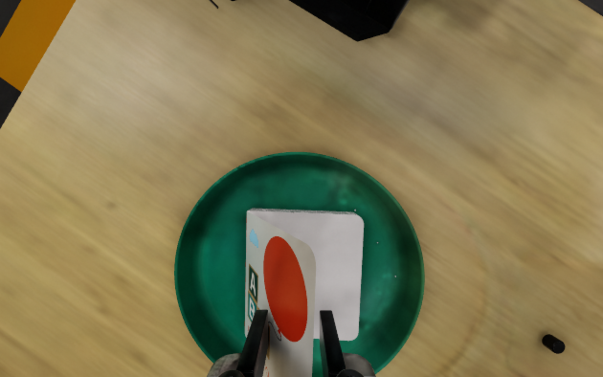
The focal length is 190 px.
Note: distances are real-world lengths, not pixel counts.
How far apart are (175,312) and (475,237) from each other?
262 mm

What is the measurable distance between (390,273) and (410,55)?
6.95 inches

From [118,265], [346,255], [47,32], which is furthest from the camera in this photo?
[47,32]

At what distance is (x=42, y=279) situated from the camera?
17.3 cm

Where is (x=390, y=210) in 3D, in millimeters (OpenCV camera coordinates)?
(69, 17, 146)

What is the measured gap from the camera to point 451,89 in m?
0.152

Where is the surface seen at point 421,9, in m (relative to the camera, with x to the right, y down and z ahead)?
(0.095, -0.142, 0.151)

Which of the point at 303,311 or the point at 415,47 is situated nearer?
the point at 303,311

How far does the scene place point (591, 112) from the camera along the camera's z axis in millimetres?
147

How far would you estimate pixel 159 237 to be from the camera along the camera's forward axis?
166mm

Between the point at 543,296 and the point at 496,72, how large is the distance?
0.602 ft

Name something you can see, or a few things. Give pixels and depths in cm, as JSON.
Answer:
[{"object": "small black cylinder", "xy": [553, 344], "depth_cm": 14.6}]

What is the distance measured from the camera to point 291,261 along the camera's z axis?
8.6 cm

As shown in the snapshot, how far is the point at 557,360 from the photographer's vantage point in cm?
15.3

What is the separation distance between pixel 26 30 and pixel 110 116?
161.6 centimetres

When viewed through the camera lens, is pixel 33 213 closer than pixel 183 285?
No

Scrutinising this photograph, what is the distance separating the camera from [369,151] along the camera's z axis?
156 mm

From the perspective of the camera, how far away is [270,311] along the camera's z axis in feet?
0.350
